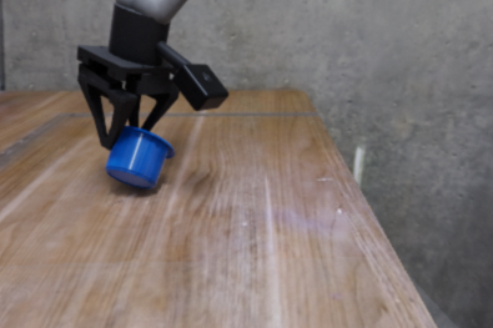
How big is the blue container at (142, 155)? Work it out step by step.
Real size ≈ 5.7 cm
Edges: (114, 145), (160, 171)
Apparent size = √((160 - 114)² + (171 - 145)²) = 53 px
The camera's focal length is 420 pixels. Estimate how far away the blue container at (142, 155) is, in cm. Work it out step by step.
Depth = focal length · real size / apparent size = 420 · 5.7 / 53 = 45.2 cm
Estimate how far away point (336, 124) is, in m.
1.031
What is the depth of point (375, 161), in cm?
107.1
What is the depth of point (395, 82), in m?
0.980
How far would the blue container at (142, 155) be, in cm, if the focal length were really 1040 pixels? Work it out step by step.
Depth = focal length · real size / apparent size = 1040 · 5.7 / 53 = 111.8 cm
